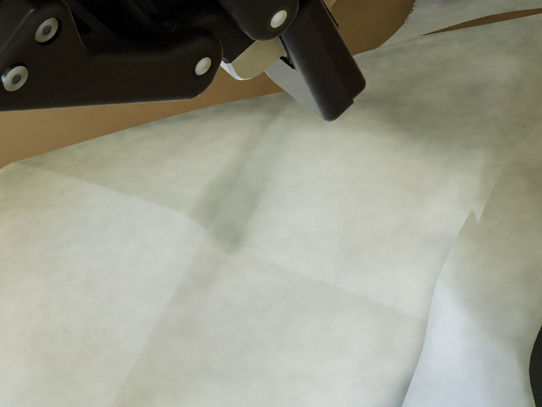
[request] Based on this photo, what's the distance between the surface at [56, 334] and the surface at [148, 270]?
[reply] 1.1 in
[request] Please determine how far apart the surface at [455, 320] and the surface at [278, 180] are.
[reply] 3.0 in
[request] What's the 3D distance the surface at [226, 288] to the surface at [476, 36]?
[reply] 4.9 in
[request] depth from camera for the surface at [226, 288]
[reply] 27.1 in
